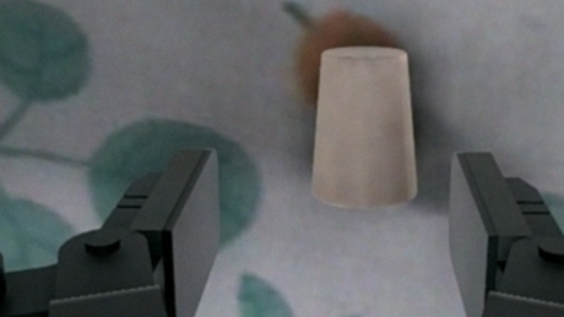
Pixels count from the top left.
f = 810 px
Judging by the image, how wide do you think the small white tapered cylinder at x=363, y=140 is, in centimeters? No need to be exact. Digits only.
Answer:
2
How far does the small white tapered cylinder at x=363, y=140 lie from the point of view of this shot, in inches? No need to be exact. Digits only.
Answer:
6
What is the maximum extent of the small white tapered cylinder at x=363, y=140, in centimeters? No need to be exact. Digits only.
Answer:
3
